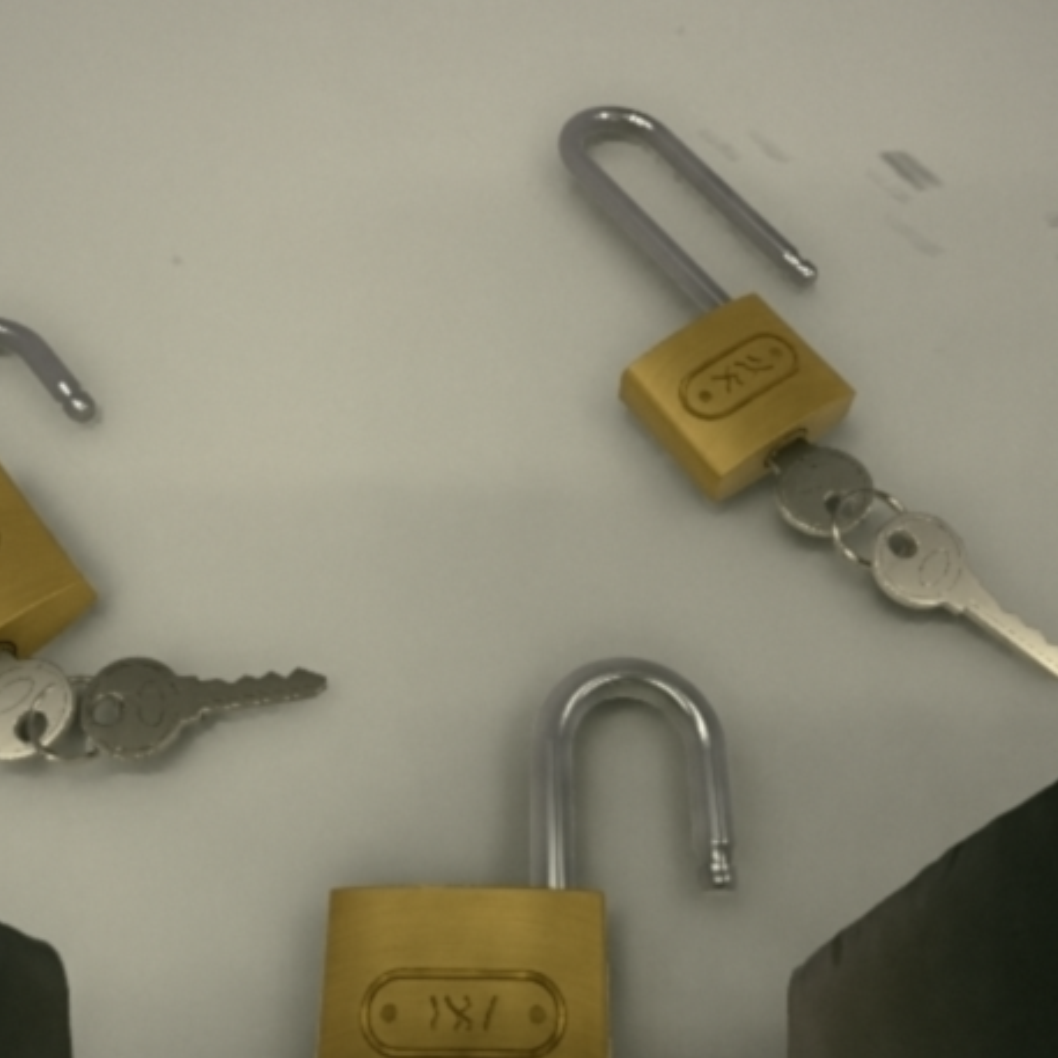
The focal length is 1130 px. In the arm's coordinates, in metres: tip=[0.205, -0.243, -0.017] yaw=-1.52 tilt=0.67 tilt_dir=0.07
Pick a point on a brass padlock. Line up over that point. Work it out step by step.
Brass padlock: at (485, 980)
Going straight down, the gripper lands at: (448, 997)
Error right in the picture ~ 0.004 m
Error up in the picture ~ 0.002 m
Picture right, in the arm's axes = (cos(yaw), sin(yaw)) = (cos(-1.52), sin(-1.52)) = (0.051, -0.999)
Picture up, in the arm's axes = (-sin(yaw), cos(yaw)) = (0.999, 0.051)
Move = error right * picture right + error up * picture up = 0.004 * (0.051, -0.999) + 0.002 * (0.999, 0.051) = (0.002, -0.004) m
New position = tip + move = (0.205, -0.243) + (0.002, -0.004) = (0.207, -0.247) m
Distance to move = sqrt(0.002**2 + (-0.004)**2) = 0.004 m
Lined up before moving (within 0.02 m)? 0.004 < 0.02, so yes
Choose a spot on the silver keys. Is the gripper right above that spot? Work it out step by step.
Silver keys: at (21, 695)
Going straight down, the gripper lands at: (448, 997)
Error right in the picture ~ -0.065 m
Error up in the picture ~ 0.042 m
Picture right, in the arm's axes = (cos(yaw), sin(yaw)) = (cos(-1.52), sin(-1.52)) = (0.051, -0.999)
Picture up, in the arm's axes = (-sin(yaw), cos(yaw)) = (0.999, 0.051)
Move = error right * picture right + error up * picture up = -0.065 * (0.051, -0.999) + 0.042 * (0.999, 0.051) = (0.039, 0.067) m
New position = tip + move = (0.205, -0.243) + (0.039, 0.067) = (0.244, -0.176) m
Distance to move = sqrt(0.039**2 + 0.067**2) = 0.078 m
Lined up (within 0.02 m)? 0.078 >= 0.02, so no
